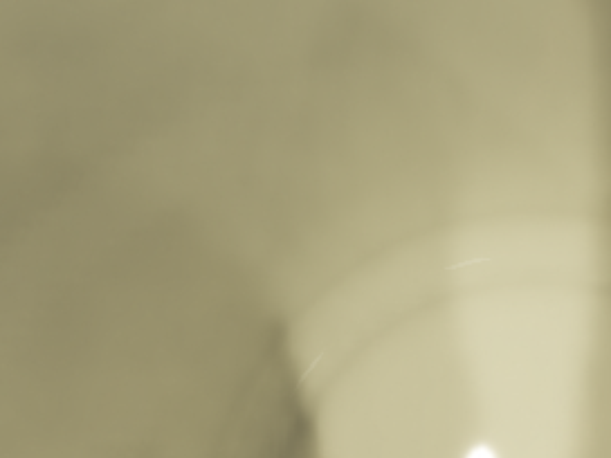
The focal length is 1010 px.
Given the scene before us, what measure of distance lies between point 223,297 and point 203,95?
0.028 metres

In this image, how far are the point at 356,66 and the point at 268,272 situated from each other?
0.027 meters

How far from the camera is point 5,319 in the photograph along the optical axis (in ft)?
0.219

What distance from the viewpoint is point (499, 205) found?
112 millimetres

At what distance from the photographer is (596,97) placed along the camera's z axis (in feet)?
0.309

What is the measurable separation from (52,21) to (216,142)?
24 mm

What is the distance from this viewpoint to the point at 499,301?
0.118 meters

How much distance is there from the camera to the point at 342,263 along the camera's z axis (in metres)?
0.111

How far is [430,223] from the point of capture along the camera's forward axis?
113 millimetres

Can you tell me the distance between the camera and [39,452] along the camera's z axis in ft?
0.241

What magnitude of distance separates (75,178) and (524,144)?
51 mm

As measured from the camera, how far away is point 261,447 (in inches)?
4.40

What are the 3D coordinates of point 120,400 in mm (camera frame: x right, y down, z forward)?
(-15, 14, 87)

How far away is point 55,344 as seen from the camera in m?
0.074

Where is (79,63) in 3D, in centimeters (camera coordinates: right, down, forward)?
(-1.4, -1.0, 6.4)

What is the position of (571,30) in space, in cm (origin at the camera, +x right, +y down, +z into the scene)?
(2.3, -1.7, 8.5)
